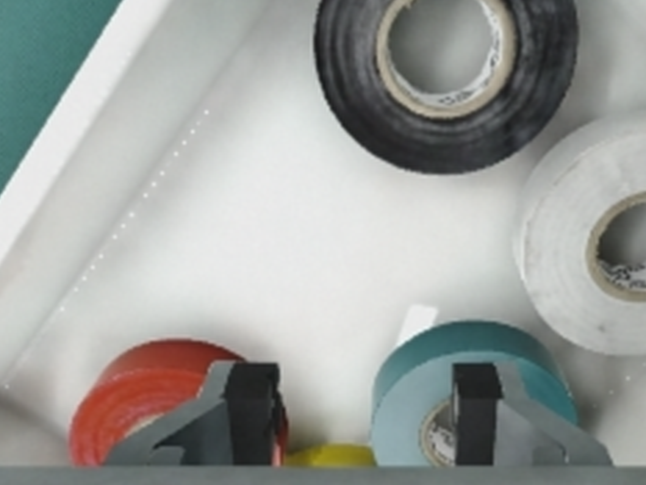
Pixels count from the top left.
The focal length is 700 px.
Operator: Find the distance between the black tape at (x=542, y=31) and the camera. (in centimeters) Reply in plain English.
Robot: It's 18 cm away.
Operator: How far back from the lens is the surface at (x=622, y=428), in centimeters? Reply in plain English.
Robot: 24 cm from the camera.
Operator: farther from camera: the surface at (x=572, y=433) or the surface at (x=289, y=322)? Reply in plain English.
Robot: The surface at (x=289, y=322) is the farther one.
